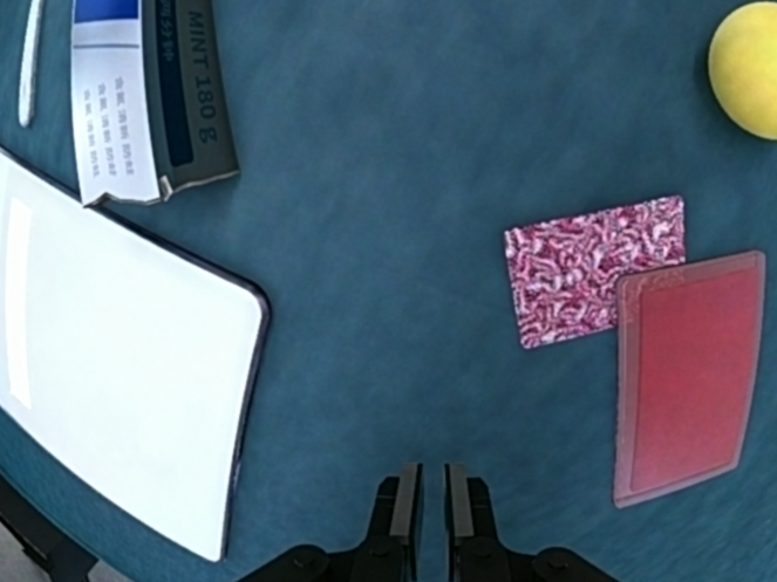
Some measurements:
**Question:** Work out how far left or right the white board at pixel [128, 416] is from the claw. Reply in plain English.
**Answer:** I'd say 18.6 cm to the left.

**Question:** Work out how far left or right the red card case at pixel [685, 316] is from the claw. Reply in plain English.
**Answer:** I'd say 11.5 cm to the right.

**Question:** Work out how far left or right the yellow ball is from the claw. Reply in plain English.
**Answer:** I'd say 12.5 cm to the right.

**Question:** Work out how far left or right the white toothbrush at pixel [28, 59] is from the claw. Reply in plain English.
**Answer:** I'd say 26.9 cm to the left.

**Question:** Work out how far left or right the pink card at pixel [558, 267] is from the claw. Reply in plain English.
**Answer:** I'd say 5.3 cm to the right.

**Question:** Work out how far left or right pixel [110, 233] is from the claw. Reply in plain English.
**Answer:** I'd say 17.3 cm to the left.

**Question:** From where the fingers are now, what move reaches pixel [108, 292]? Give all three directions. Reply in plain English.
**Answer:** Go 18.0 cm to the left, 4.9 cm up and 6.4 cm forward.

